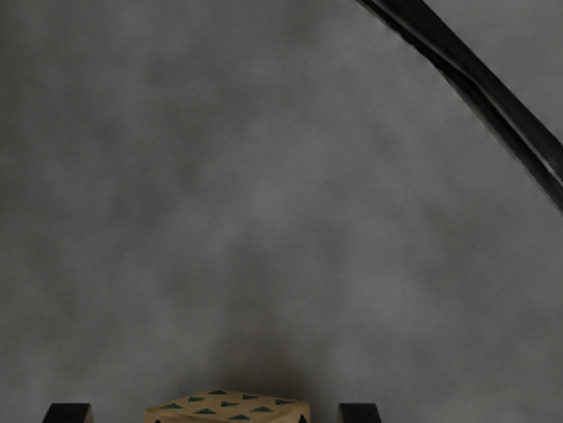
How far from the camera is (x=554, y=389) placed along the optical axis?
0.508 feet

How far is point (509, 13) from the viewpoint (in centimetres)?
16.4

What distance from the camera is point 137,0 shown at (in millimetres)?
210

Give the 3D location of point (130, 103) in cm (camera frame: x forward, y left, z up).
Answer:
(21.0, 4.2, 3.0)

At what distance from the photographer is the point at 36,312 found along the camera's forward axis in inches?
8.82

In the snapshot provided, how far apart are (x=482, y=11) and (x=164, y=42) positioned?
0.272 feet

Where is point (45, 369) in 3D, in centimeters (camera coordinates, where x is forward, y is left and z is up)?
(22.1, 7.1, -4.8)

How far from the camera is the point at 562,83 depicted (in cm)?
15.8

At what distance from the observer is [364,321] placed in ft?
0.57

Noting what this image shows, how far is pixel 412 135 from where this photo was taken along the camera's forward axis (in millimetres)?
172

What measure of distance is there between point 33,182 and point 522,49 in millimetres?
142

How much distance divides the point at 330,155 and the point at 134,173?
59 mm

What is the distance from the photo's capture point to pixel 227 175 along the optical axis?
0.636 ft

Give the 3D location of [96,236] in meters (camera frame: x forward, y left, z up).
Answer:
(0.214, 0.053, -0.007)

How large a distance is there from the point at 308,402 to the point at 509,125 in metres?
0.12

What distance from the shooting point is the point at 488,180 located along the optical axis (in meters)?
0.16
